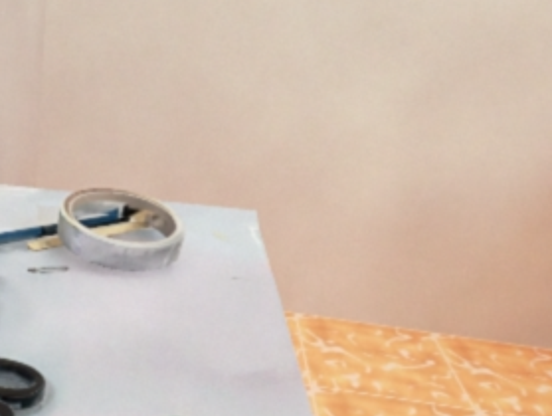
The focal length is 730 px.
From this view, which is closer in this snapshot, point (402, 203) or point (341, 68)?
point (341, 68)

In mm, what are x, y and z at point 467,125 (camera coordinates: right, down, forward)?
(492, -211, 2050)

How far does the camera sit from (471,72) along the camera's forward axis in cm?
200.7

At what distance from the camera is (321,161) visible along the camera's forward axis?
6.726ft

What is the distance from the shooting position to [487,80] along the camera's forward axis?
2017 mm

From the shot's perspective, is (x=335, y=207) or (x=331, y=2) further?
(x=335, y=207)

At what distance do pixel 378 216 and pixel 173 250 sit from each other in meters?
1.681

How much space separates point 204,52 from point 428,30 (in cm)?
56.3

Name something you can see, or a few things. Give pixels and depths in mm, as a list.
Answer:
- blue pencil [16,236]: 453 mm
- tape roll [125,258]: 445 mm

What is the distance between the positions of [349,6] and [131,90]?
593 millimetres

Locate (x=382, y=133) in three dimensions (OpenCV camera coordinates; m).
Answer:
(0.276, -0.194, 2.039)

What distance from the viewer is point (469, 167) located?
2.086 metres

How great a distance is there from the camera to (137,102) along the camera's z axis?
196.0 centimetres

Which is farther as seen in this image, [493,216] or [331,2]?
[493,216]

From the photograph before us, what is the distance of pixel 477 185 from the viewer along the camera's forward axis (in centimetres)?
210.4

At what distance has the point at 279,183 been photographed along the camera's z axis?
2060 mm

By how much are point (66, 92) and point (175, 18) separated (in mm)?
350

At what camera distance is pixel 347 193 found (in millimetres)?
2084
